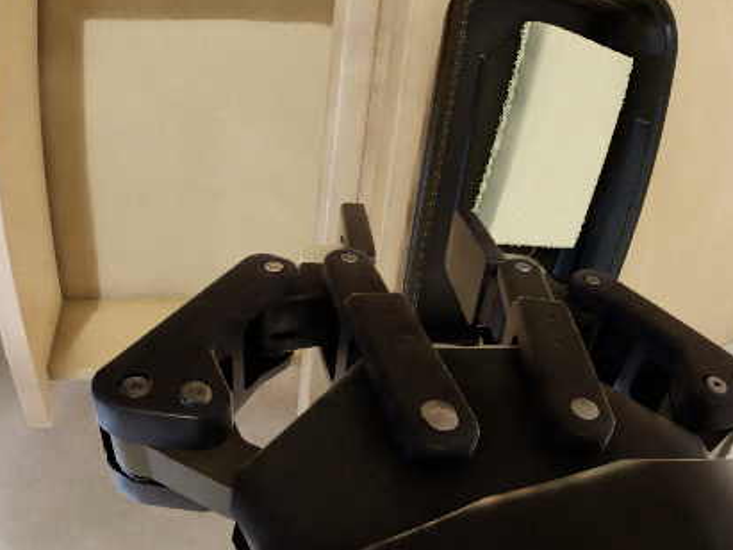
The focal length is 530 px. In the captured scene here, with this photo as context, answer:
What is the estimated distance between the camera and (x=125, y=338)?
0.393 metres

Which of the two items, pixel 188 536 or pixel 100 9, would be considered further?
pixel 188 536

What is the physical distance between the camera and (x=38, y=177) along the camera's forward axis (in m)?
0.339

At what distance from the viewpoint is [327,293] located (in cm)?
12.1

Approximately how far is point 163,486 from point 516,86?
0.238 metres

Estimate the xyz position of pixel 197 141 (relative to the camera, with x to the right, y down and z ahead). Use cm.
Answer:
(-13.5, -10.4, 39.4)

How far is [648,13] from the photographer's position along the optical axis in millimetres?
226

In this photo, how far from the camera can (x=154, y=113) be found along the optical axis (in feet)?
1.213

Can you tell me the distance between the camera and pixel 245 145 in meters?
0.410

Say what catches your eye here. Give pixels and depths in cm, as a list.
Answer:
- pale yellow sponge (562,116): 24.8 cm

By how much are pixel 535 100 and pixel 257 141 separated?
0.246m

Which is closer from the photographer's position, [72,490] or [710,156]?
[710,156]

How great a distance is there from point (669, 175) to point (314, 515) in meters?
0.375

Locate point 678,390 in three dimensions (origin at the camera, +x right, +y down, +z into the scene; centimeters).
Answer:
(6.6, 2.6, 9.8)

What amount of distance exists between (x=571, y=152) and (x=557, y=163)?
11 mm

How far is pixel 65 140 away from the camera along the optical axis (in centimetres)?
35.3

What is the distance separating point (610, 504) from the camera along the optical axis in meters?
0.041

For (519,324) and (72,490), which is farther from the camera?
(72,490)
